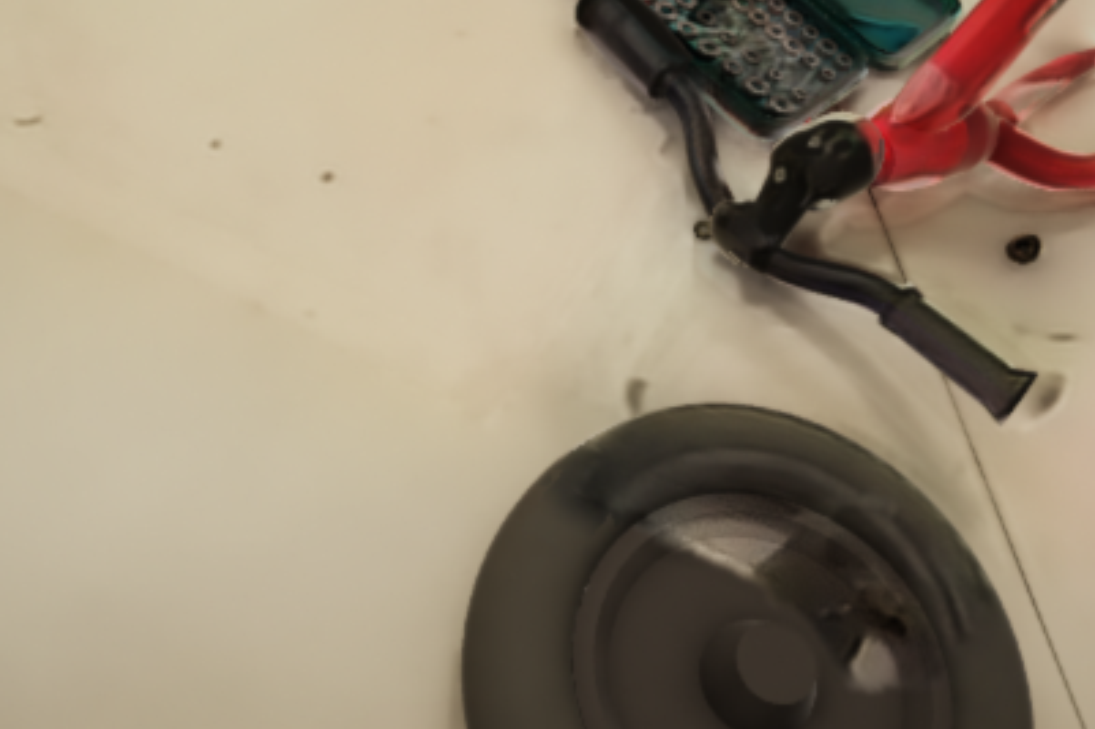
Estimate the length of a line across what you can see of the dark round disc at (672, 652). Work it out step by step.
Actual span: about 28.0 cm
Edges: (461, 652), (1021, 652)
Span in pixels = 1021 - 461 = 560 px
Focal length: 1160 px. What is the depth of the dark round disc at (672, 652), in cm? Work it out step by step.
Distance = focal length * actual span / span in pixels = 1160 * 28.0 / 560 = 58.0 cm
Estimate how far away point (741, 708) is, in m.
0.545
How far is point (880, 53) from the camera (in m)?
0.843
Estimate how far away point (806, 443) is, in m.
0.612
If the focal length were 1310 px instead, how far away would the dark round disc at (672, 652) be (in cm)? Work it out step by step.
Distance = focal length * actual span / span in pixels = 1310 * 28.0 / 560 = 65.5 cm
